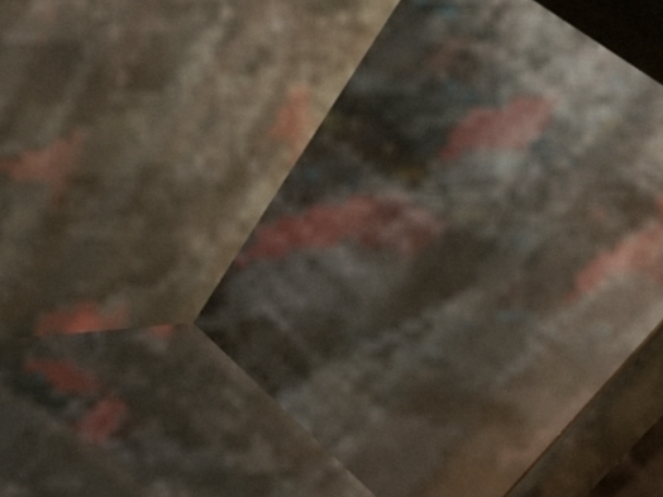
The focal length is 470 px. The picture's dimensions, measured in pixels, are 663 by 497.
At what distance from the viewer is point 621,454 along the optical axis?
33.7 centimetres

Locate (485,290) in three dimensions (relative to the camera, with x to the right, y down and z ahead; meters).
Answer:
(0.220, 0.061, 0.625)

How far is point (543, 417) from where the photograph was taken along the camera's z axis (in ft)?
1.864

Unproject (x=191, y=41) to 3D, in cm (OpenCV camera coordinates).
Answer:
(-13.0, -20.6, 57.6)

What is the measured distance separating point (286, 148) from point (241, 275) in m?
0.215

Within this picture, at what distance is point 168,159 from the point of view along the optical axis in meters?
0.649

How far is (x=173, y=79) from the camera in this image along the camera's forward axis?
58.9 cm

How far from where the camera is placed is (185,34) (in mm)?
567

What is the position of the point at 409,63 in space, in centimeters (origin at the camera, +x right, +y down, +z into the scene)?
(12.4, -25.7, 71.1)

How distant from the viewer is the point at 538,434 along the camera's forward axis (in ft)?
1.868

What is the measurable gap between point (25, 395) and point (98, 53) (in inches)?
13.72

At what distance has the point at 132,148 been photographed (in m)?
0.606

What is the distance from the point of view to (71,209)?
0.601 m

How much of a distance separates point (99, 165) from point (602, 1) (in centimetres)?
57.5

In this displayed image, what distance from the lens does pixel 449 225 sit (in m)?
0.659
